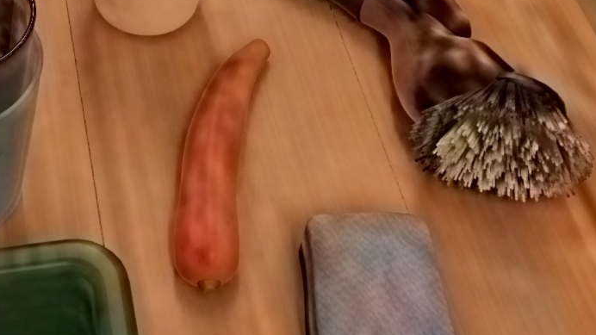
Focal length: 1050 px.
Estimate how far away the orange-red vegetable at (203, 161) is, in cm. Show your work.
Actual span ≈ 2.7 cm
Opposite edges: (182, 158), (238, 167)
Apparent span = sqrt((238 - 182)^2 + (167 - 158)^2) = 57 px
Distance = focal length * actual span / apparent span = 1050 * 2.7 / 57 = 49.7 cm
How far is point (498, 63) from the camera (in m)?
0.520
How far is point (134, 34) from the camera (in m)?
0.581
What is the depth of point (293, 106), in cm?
55.5
